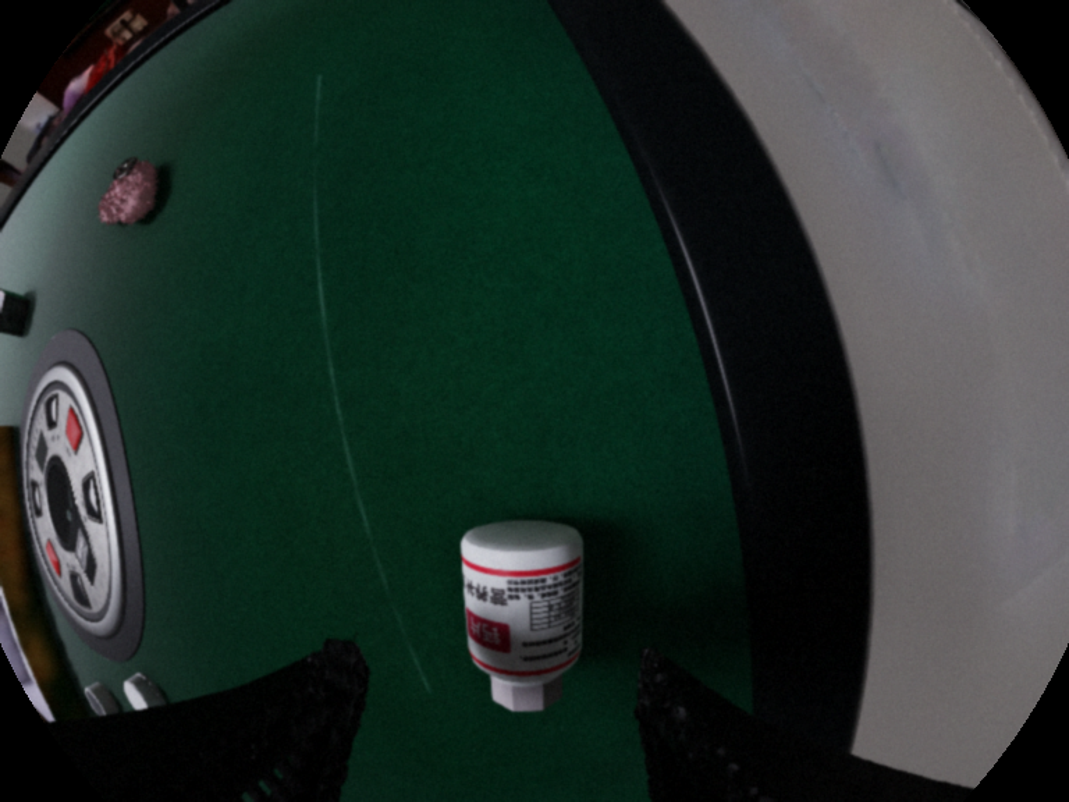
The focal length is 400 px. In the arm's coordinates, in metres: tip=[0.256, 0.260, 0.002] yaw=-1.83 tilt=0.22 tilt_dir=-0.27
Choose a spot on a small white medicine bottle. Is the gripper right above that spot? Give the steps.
Small white medicine bottle: at (536, 588)
Going straight down, the gripper lands at: (502, 634)
Gap right in the picture ≈ 0.009 m
Gap up in the picture ≈ 0.015 m
Picture right, in the arm's axes = (cos(yaw), sin(yaw)) = (cos(-1.83), sin(-1.83)) = (-0.256, -0.967)
Picture up, in the arm's axes = (-sin(yaw), cos(yaw)) = (0.967, -0.256)
Move = gap right × picture right + gap up × picture up = 0.009 × (-0.256, -0.967) + 0.015 × (0.967, -0.256) = (0.012, -0.013) m
Target = tip + move = (0.256, 0.260) + (0.012, -0.013) = (0.268, 0.247) m
Distance to move = √(0.012² + (-0.013)²) = 0.018 m
Lined up (within 0.02 m)? 0.018 < 0.02, so yes
